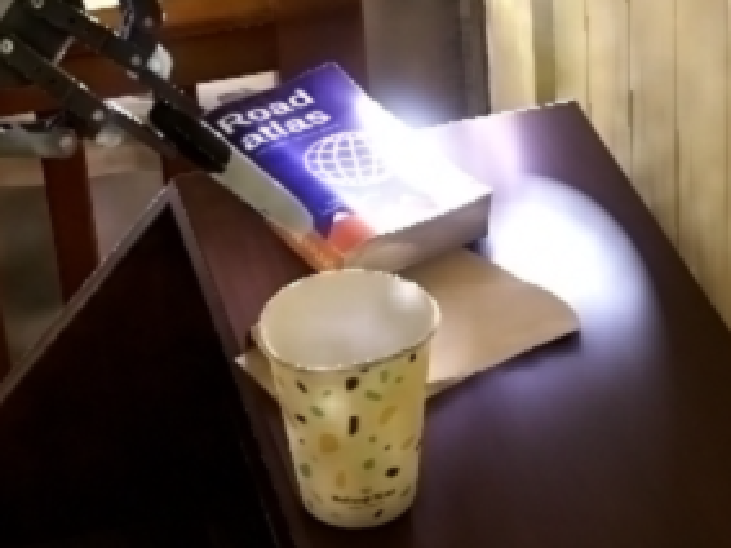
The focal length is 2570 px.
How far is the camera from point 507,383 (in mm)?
1432

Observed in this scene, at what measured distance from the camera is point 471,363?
4.740ft

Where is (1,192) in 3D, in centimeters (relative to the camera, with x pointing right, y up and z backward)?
(-31.4, 7.0, -220.2)

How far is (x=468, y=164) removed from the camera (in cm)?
162.2

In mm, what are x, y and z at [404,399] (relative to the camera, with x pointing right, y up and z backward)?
(19, -62, -1295)

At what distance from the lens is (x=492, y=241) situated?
5.081 feet

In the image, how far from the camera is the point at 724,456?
1369 millimetres

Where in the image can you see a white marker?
(262, 187)

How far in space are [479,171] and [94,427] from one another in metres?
0.313

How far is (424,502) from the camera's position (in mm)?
1352

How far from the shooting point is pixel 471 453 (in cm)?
138.3

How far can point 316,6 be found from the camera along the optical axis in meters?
2.129

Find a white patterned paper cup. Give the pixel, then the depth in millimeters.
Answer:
[360,463], 1308 millimeters
